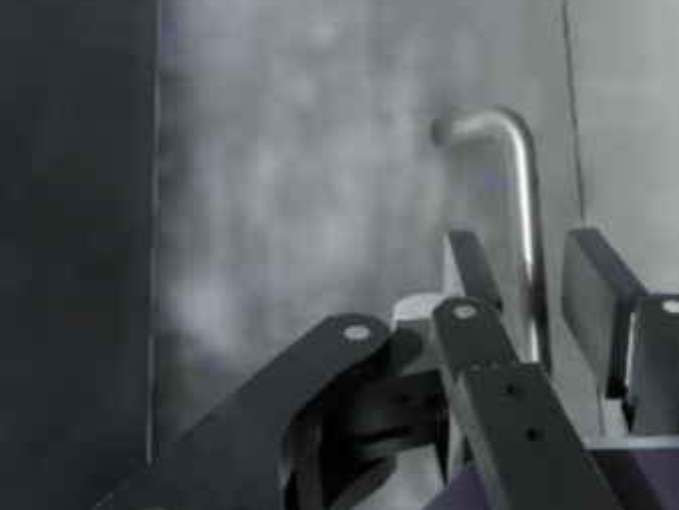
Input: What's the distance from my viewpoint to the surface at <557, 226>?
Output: 23.8 cm.
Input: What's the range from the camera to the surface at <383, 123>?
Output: 18.1 cm.
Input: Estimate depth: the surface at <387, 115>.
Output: 18.3 cm.
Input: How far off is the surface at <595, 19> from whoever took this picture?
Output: 28.1 cm.
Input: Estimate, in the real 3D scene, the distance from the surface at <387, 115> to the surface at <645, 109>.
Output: 17.4 cm.
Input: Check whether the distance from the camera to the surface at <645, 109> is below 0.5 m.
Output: Yes.
